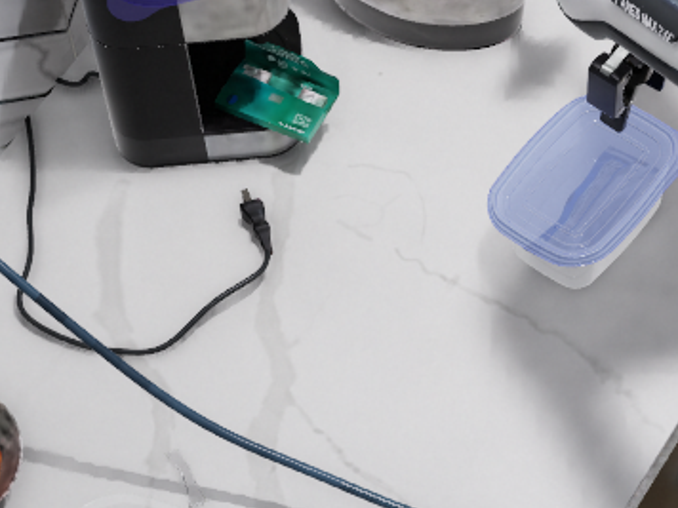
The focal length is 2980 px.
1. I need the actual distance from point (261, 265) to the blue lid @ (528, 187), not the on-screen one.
0.23 m
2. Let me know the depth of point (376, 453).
2.39 m
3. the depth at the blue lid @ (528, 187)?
2.44 m
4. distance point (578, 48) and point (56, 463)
0.59 m
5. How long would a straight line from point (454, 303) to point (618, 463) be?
0.20 m
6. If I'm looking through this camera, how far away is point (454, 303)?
2.47 m
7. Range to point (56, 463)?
2.41 m
